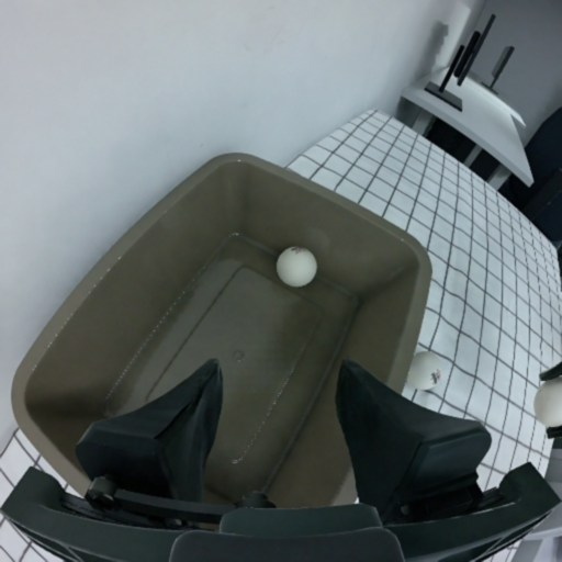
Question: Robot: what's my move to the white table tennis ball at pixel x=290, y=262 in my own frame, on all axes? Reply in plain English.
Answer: Along the gripper's own axes, the white table tennis ball at pixel x=290, y=262 is offset from the fingertips by 0.010m to the right, 0.017m up and 0.158m forward.

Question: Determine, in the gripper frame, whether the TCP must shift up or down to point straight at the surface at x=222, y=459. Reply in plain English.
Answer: In the gripper's frame, the vertical direction toward the surface at x=222, y=459 is down.

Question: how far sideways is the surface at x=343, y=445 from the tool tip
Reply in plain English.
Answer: The side-to-side move that centers the gripper on the surface at x=343, y=445 is 0.040m to the right.

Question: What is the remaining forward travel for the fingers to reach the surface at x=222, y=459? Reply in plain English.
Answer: Along the tool axis, the surface at x=222, y=459 sits beyond the tool tip by 0.054m.

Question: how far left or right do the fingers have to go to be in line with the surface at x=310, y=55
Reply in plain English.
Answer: The left-right offset of the surface at x=310, y=55 with respect to the end effector is 0.037m to the right.

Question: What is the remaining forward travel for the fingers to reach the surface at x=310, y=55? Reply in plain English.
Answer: Along the tool axis, the surface at x=310, y=55 sits beyond the tool tip by 0.214m.

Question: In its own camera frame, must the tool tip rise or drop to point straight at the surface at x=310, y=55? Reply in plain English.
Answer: In this camera frame, the fingers aim at the surface at x=310, y=55 once they move up.

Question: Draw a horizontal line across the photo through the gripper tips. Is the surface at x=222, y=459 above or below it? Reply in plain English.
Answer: The surface at x=222, y=459 appears below the gripper tips in the photo.

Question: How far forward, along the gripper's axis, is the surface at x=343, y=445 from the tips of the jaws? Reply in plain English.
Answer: Projected onto the approach axis, the distance from the fingertips to the surface at x=343, y=445 comes to 0.025m.

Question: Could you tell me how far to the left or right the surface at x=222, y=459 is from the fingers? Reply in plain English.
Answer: The left/right gap between the gripper fingers and the surface at x=222, y=459 measures 0.050m to the left.

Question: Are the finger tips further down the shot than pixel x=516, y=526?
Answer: No.

